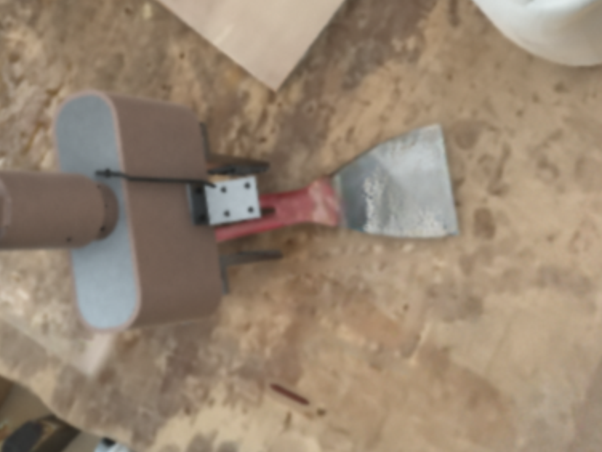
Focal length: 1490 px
Operator: How far is the surface at column 220, row 401 from the red handled scraper at column 405, row 199?
A: 418 mm
B: 847 mm
C: 1719 mm
D: 206 mm
Robot: D
Operator: Work out how far the red handled scraper at column 405, row 199 is from the camera's viewpoint.
A: 1774 mm
B: 2926 mm
C: 652 mm
D: 1075 mm
Robot: D
Operator: For this image, determine the depth of the surface at column 300, row 189.
A: 403 mm
B: 663 mm
C: 1792 mm
D: 1090 mm
Robot: D
Operator: Need depth of the surface at column 442, row 263 from the camera.
A: 572 mm
B: 1073 mm
C: 305 mm
D: 163 mm
Robot: B
